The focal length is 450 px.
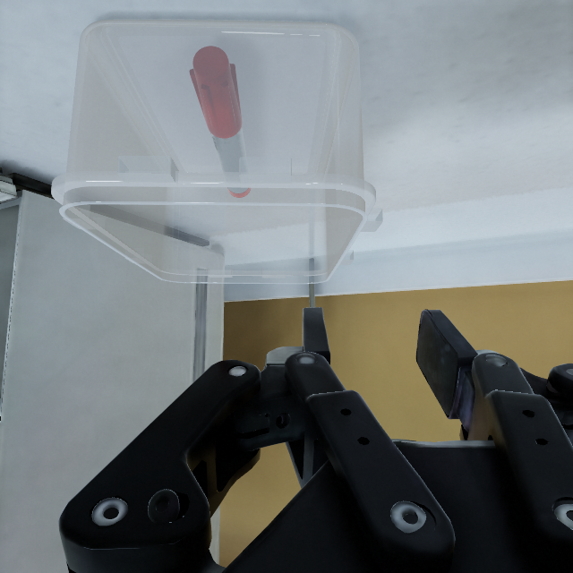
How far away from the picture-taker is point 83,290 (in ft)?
1.17

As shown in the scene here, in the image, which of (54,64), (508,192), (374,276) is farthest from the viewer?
(374,276)

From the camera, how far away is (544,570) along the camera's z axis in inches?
2.69

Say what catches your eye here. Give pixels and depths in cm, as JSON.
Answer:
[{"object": "translucent plastic container", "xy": [252, 161], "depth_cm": 14.6}]

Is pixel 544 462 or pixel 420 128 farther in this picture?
pixel 420 128

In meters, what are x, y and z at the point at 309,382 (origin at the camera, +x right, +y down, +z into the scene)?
(0.006, 0.023, 0.110)

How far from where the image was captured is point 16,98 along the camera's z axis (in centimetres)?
23.5

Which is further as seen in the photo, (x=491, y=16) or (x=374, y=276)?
(x=374, y=276)

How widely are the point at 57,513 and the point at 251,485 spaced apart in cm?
34.4

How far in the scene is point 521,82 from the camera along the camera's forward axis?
0.22 meters

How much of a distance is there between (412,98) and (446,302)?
35.3 centimetres

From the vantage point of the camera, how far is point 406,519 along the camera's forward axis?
0.07 m

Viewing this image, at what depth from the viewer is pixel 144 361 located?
405 mm

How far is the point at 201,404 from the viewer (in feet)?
0.33

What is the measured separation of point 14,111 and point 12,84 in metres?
0.03

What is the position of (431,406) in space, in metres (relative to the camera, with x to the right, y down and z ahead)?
(0.170, 0.142, 0.534)

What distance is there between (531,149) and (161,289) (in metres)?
0.32

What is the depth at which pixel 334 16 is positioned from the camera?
0.580 feet
